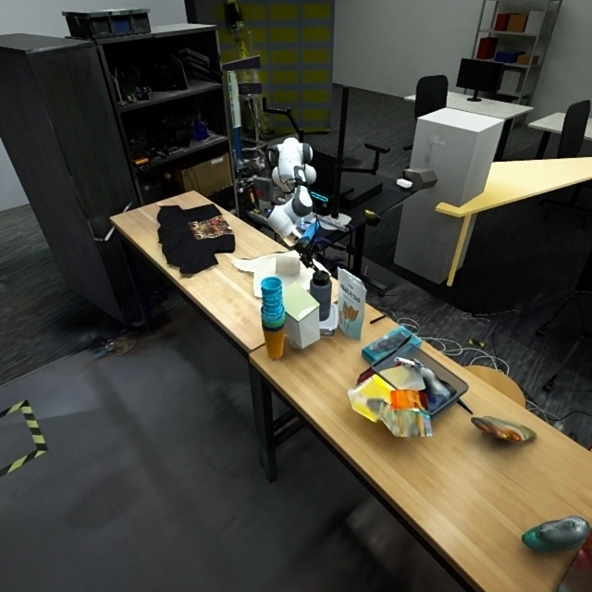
Query: What's the distance to point (510,560) from the camera position?
Options: 0.7 m | 1.1 m | 2.5 m | 1.6 m
Result: 1.1 m
Query: What's the range from the camera to point (116,468)?
Options: 2.3 m | 0.8 m | 0.5 m | 1.4 m
Result: 2.3 m
Query: Please report the distance between the lens and point (499,523).
Options: 0.6 m | 1.1 m | 0.8 m
Result: 1.1 m
Query: Point (377,495) from point (116,468), distance?
Options: 1.6 m | 0.9 m | 2.9 m | 0.5 m
Result: 1.6 m
Query: What is the direct line distance between point (510,560) and point (179,132)?
Options: 8.5 m | 5.2 m | 3.1 m
Result: 3.1 m
Query: Is point (240,260) in front of point (179,132), as seen from the camera?
Options: No | Yes
Result: Yes
Query: What depth does the camera see point (164,87) at?
Options: 4.4 m | 2.9 m
Result: 2.9 m
Query: How far is point (377,495) from me, looking through this camera?
Options: 1.3 m | 0.6 m
Result: 1.3 m
